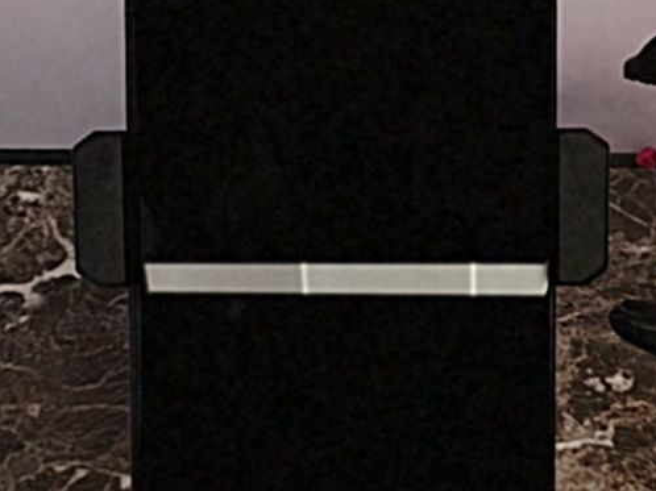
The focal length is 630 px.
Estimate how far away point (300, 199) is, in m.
0.104
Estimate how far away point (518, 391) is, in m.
0.104
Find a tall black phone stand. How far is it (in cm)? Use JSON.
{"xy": [581, 174], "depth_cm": 9.9}
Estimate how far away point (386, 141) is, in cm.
10.3
